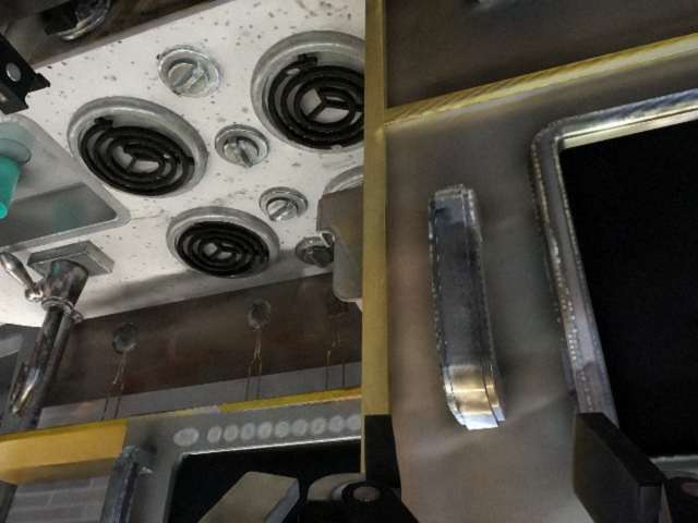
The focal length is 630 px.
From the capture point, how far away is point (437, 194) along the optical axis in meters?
0.27

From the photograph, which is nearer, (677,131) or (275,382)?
(677,131)

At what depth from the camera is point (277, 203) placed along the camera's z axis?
677mm

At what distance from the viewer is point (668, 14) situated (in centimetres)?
32.9

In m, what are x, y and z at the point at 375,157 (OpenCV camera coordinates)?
(0.014, -0.056, 0.337)

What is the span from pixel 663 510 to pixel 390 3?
0.38m

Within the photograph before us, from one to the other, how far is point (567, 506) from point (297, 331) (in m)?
0.57

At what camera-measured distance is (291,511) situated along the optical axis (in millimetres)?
111

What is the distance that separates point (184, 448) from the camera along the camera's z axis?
0.55 metres

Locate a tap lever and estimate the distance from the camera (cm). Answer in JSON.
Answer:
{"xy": [7, 260], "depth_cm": 74.9}

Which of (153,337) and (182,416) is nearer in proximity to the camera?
(182,416)

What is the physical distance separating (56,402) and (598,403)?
0.81 meters

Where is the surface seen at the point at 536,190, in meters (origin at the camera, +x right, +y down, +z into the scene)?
(0.087, -0.033, 0.292)

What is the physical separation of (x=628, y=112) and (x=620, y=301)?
0.09 m

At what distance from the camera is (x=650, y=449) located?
0.22 m

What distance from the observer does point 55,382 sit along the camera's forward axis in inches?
34.51

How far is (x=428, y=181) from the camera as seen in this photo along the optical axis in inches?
12.60

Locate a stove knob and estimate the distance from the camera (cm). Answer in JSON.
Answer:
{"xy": [312, 253], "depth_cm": 74.5}

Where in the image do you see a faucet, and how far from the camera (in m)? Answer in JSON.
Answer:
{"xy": [21, 392], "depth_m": 0.694}

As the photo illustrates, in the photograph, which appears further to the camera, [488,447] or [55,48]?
[55,48]
